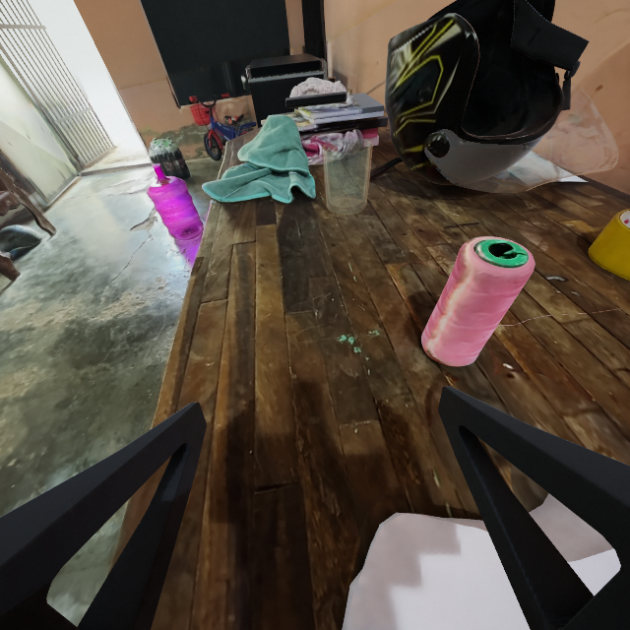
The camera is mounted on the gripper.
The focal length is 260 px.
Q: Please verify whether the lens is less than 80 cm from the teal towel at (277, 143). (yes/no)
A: Yes.
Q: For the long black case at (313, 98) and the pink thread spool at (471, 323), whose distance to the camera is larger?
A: The long black case is deeper.
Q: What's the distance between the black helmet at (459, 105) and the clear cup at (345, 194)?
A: ~17.9 cm
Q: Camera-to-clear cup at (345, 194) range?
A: 42.4 cm or so.
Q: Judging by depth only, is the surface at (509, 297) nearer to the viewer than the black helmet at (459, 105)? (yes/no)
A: Yes.
